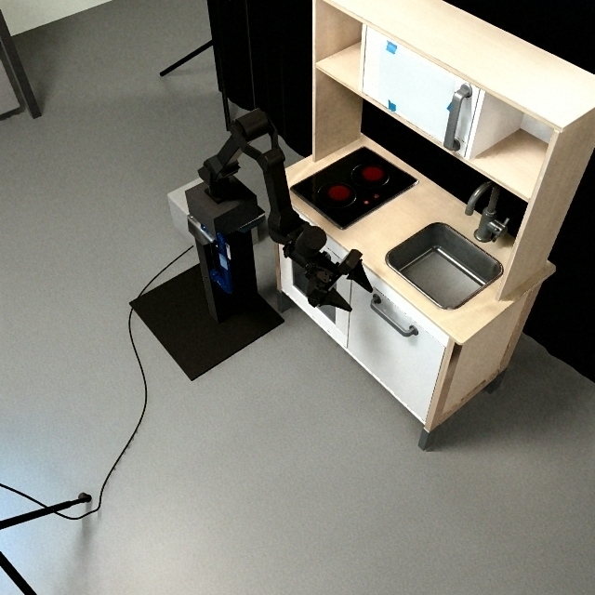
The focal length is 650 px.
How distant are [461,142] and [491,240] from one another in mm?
368

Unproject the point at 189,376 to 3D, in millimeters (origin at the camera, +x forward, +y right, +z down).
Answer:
(2023, -339, 246)

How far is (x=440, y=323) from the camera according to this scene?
1.451 m

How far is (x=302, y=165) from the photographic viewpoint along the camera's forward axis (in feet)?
5.931

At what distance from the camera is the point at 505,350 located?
5.916 ft

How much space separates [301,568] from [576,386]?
39.42 inches

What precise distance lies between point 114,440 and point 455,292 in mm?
1068

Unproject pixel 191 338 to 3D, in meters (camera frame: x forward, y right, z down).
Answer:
(2.113, -0.348, 0.135)

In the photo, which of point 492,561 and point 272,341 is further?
point 272,341

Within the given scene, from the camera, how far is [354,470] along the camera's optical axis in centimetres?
182.8

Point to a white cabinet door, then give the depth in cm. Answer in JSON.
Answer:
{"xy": [413, 360], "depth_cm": 163.9}

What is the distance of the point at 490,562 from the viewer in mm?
1663

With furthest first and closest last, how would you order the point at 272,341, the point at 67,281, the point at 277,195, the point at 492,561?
the point at 67,281 > the point at 272,341 > the point at 492,561 > the point at 277,195

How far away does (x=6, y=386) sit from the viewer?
2028 millimetres

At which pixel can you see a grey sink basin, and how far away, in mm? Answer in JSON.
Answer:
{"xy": [434, 270], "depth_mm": 1654}

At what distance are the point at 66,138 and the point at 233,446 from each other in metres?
1.683

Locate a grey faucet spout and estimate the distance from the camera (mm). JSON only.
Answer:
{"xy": [494, 201], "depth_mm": 1521}

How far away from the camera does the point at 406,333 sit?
1.543 metres

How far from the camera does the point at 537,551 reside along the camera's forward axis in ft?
5.505

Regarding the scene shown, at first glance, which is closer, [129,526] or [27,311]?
[129,526]
